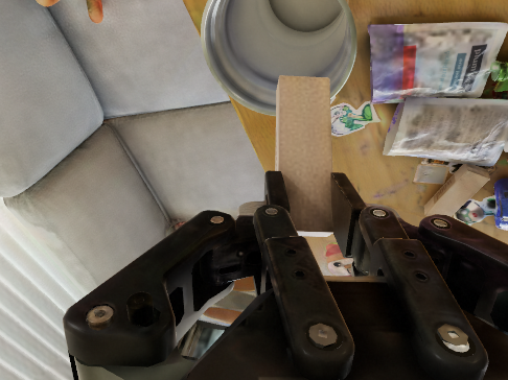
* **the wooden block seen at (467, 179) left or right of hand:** right
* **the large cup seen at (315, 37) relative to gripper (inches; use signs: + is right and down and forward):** 1.4, -2.3, 7.6
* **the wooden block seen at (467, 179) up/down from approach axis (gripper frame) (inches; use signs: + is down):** 3.0
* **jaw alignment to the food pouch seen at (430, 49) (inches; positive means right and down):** 4.9, -2.0
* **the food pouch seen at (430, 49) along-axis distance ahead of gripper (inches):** 6.3
